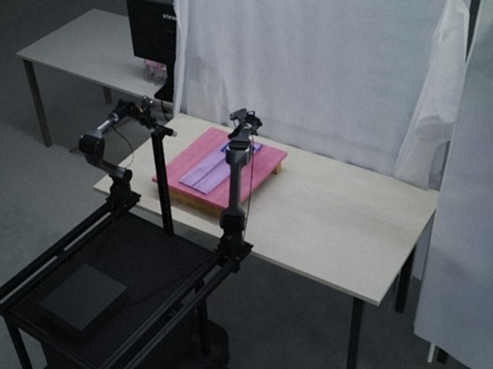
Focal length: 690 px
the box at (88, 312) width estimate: 0.3 m
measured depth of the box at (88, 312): 2.5 m
